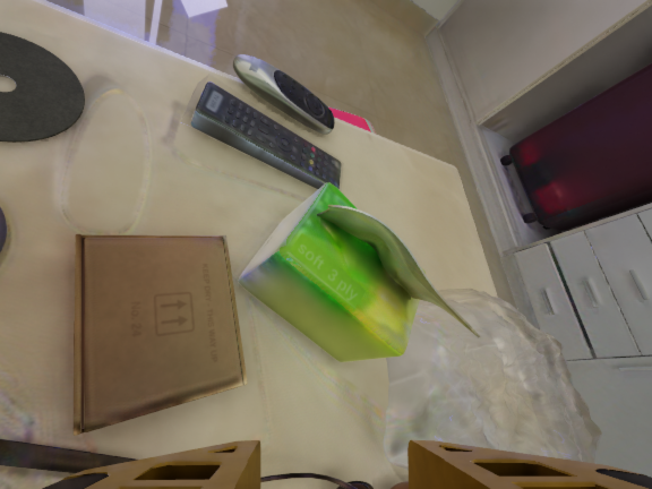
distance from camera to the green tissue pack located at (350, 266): 0.23m
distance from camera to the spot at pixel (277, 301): 0.25m
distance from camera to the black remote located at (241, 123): 0.30m
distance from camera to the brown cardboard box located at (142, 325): 0.18m
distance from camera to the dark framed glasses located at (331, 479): 0.21m
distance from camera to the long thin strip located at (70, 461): 0.16m
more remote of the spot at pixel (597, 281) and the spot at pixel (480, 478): The spot at pixel (597, 281)
